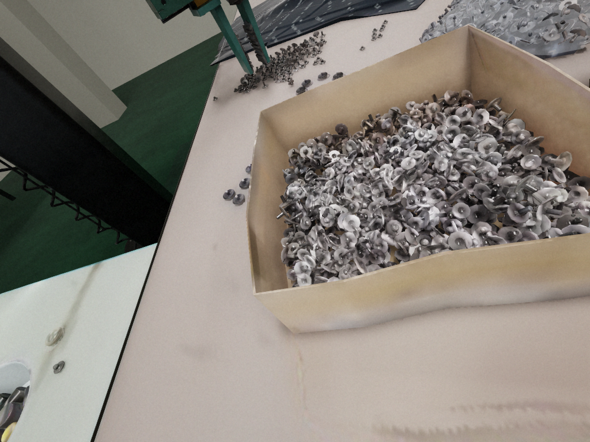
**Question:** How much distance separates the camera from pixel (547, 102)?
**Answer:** 130 mm

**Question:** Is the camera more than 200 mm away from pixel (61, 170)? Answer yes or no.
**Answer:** yes

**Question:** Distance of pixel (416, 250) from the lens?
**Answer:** 126 mm

